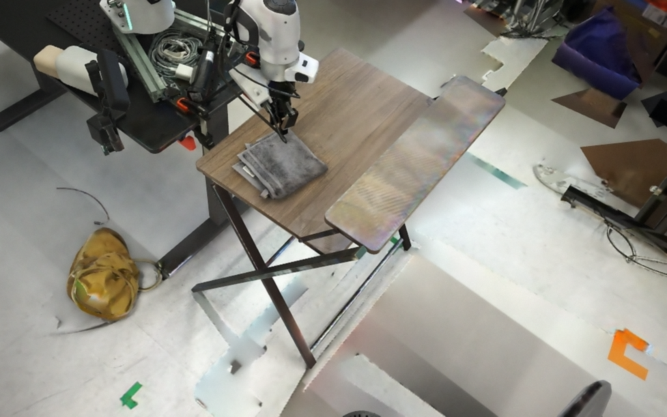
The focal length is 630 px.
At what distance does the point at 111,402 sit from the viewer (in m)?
1.908

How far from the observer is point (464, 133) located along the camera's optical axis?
1.561 meters

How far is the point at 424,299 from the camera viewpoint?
222.3 centimetres

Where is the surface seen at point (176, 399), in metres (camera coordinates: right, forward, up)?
(-0.484, 1.932, -0.591)

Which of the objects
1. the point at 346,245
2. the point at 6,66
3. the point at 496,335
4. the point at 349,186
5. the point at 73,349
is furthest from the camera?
the point at 6,66

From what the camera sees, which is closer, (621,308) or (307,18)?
(621,308)

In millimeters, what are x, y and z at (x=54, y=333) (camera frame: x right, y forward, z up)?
(-903, 2023, -404)

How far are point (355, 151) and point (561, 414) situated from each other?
0.868 meters

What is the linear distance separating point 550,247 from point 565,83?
997mm

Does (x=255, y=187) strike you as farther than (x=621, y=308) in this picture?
No

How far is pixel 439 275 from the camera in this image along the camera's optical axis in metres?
2.287

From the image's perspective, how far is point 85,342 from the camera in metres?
2.015

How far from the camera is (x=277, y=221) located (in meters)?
1.505

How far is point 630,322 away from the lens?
2245mm

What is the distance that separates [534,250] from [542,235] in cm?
8.7

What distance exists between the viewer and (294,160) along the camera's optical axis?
63.20 inches

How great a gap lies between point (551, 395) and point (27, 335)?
1.710m
